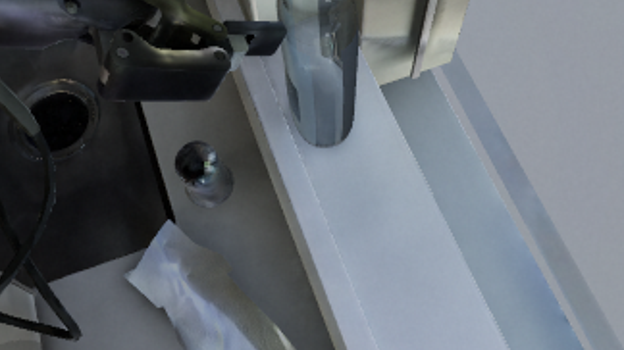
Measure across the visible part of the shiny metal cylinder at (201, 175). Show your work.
Real span ≈ 3.7 cm
Edge pixels: (185, 186), (221, 162)
Span in pixels = sqrt((221 - 185)^2 + (186 - 162)^2) = 43 px
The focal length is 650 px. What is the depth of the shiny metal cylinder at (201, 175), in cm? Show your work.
Distance from the camera = focal length * real span / span in pixels = 650 * 3.7 / 43 = 55.9 cm
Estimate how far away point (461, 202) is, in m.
0.608
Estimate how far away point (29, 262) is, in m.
0.316
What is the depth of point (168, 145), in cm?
63.9
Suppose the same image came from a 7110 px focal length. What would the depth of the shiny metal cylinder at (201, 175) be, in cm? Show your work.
Distance from the camera = focal length * real span / span in pixels = 7110 * 3.7 / 43 = 611.8 cm
